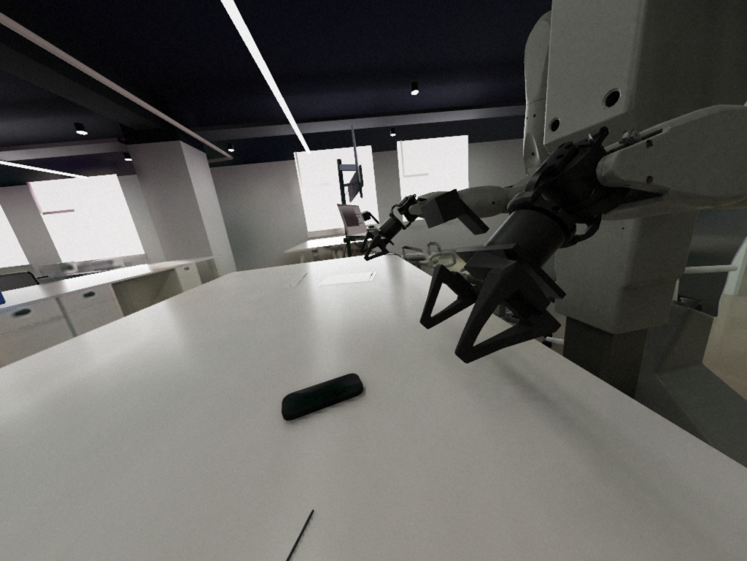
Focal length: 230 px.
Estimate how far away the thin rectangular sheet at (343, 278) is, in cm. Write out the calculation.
True span ~ 24.3 cm
Endpoints: (323, 280), (374, 276)
Span in the image = sqrt((374 - 323)**2 + (280 - 276)**2) = 51 px
Depth = focal length * true span / span in the image = 230 * 24.3 / 51 = 109.6 cm
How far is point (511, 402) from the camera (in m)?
0.291
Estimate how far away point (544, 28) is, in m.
0.622
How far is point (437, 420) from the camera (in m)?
0.277
